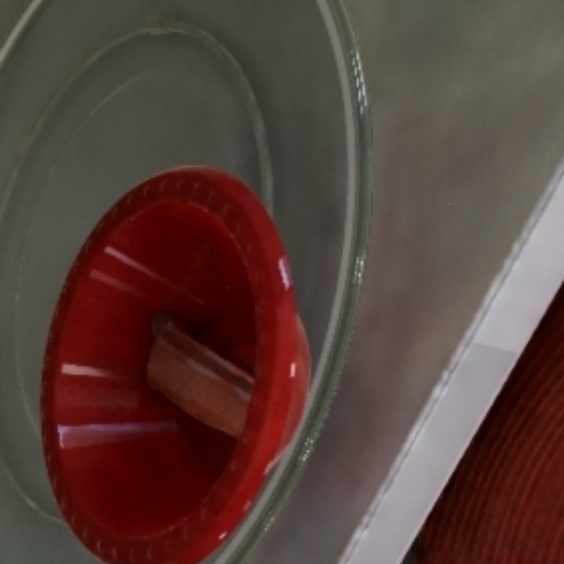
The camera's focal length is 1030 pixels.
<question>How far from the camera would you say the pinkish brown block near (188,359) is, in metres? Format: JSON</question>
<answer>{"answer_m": 0.401}</answer>
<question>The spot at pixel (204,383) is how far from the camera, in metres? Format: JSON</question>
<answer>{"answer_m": 0.393}</answer>
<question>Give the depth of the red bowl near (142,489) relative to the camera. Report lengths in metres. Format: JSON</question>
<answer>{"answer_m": 0.394}</answer>
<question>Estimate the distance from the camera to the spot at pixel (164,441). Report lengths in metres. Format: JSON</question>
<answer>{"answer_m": 0.416}</answer>
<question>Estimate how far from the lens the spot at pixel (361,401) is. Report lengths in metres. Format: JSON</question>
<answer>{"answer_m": 0.384}</answer>
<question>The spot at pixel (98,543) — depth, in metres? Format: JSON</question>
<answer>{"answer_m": 0.368}</answer>
